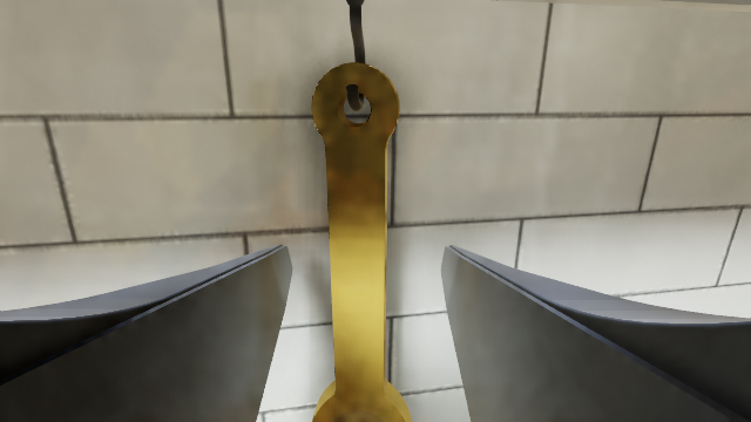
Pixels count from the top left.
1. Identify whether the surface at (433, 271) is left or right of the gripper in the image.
Right.
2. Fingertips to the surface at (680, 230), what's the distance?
Approximately 0.134 metres.
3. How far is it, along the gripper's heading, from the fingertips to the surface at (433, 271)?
Approximately 0.013 metres.
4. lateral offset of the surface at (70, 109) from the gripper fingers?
Left 0.082 metres.
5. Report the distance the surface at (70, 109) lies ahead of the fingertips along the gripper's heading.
Approximately 0.023 metres.
